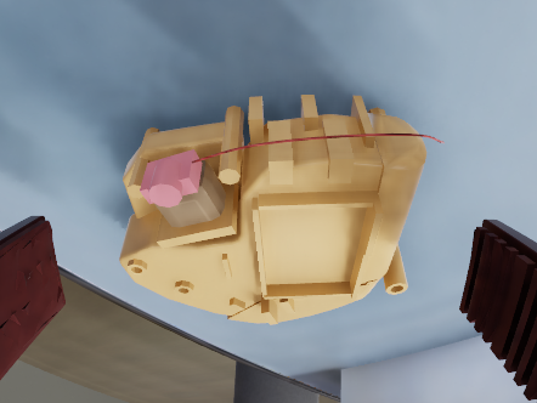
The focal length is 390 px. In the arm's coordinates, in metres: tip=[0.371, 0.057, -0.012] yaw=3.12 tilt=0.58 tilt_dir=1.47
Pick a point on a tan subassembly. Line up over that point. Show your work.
Tan subassembly: pixel (276, 245)
Spot straight below the gripper: (266, 211)
Offset right in the image ≈ 0.002 m
Offset up in the image ≈ -0.013 m
Image right, in the arm's axes = (cos(yaw), sin(yaw)) = (cos(3.12), sin(3.12)) = (-1.000, 0.022)
Image up, in the arm's axes = (-sin(yaw), cos(yaw)) = (-0.022, -1.000)
Move = offset right × image right + offset up × image up = 0.002 × (-1.000, 0.022) + (-0.013) × (-0.022, -1.000) = (-0.002, 0.013) m
Goal = tip + move = (0.371, 0.057) + (-0.002, 0.013) = (0.369, 0.070) m
Distance to move = √((-0.002)² + 0.013²) = 0.013 m
Lined up to begin with (within 0.02 m)? 0.013 < 0.02, so yes
